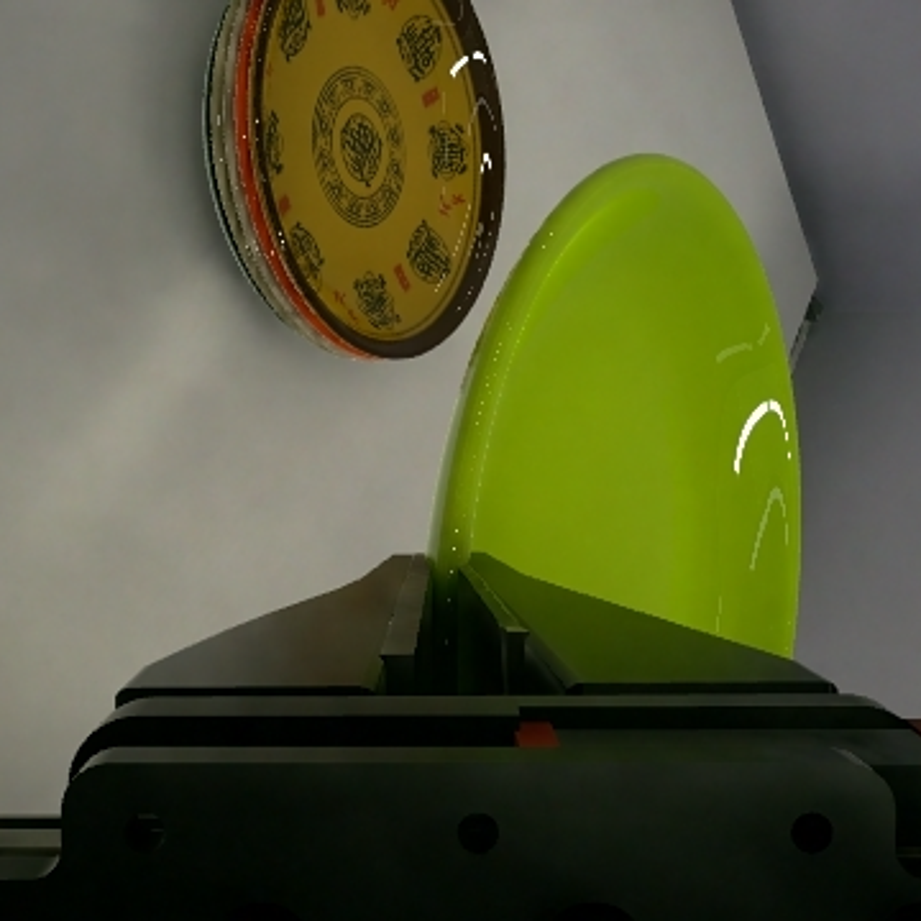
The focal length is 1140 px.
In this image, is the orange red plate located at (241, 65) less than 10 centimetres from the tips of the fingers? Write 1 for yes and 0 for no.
0
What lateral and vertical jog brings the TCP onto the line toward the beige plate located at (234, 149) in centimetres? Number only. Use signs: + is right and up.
[-5.8, 11.3]
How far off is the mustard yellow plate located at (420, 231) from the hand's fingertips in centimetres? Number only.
30.4
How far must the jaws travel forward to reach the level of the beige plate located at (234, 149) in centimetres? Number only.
19.3
